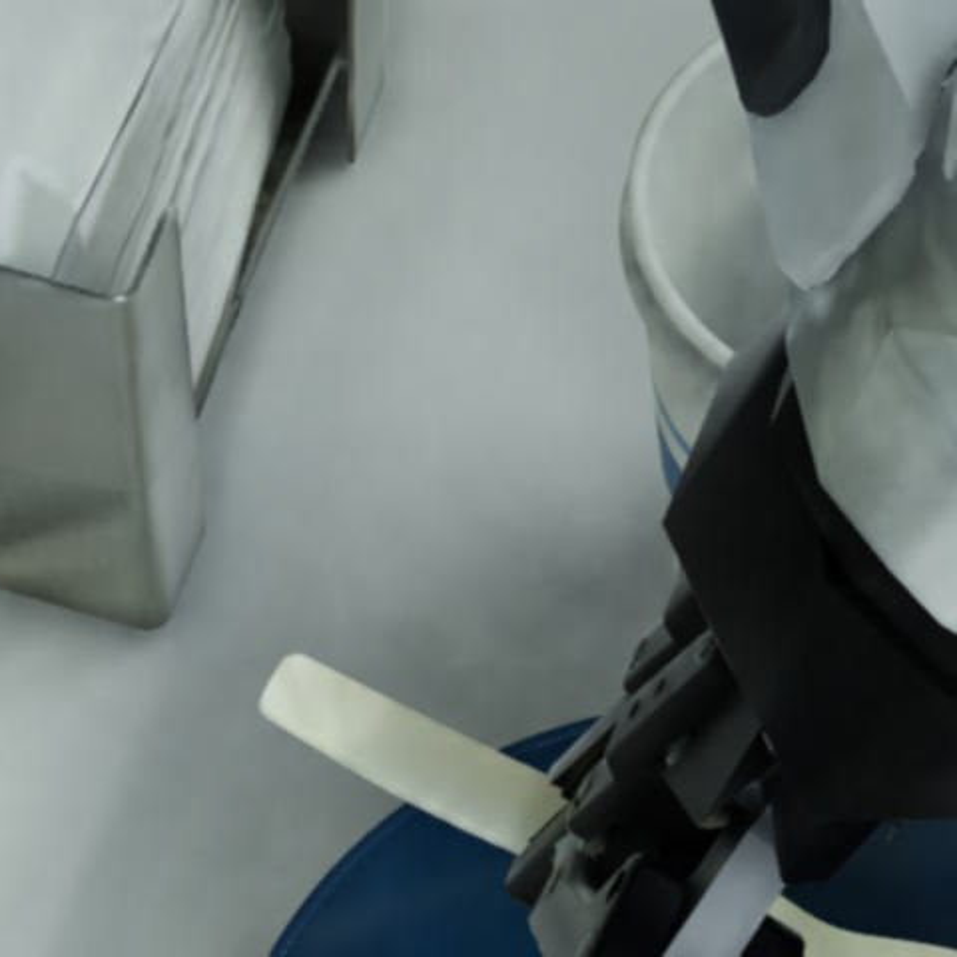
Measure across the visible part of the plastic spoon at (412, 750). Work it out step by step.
Real span: about 1.4 cm
Opposite edges: (392, 793), (429, 717)
Apparent span = sqrt((429 - 392)^2 + (793 - 717)^2) = 85 px
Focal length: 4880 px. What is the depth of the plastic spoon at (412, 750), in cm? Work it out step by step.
Distance = focal length * real span / apparent span = 4880 * 1.4 / 85 = 80.4 cm
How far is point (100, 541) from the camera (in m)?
0.900
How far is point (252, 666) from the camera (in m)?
0.920
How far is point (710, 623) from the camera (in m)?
0.647
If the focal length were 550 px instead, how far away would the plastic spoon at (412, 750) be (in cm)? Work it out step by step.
Distance = focal length * real span / apparent span = 550 * 1.4 / 85 = 9.1 cm
